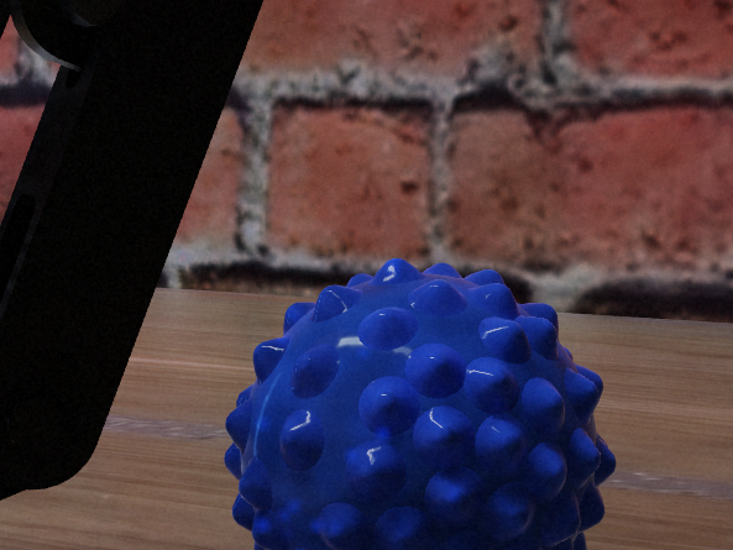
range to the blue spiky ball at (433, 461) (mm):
398
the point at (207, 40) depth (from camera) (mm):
231
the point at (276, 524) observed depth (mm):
412
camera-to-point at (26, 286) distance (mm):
229
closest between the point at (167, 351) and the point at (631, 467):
point at (631, 467)
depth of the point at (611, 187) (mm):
923
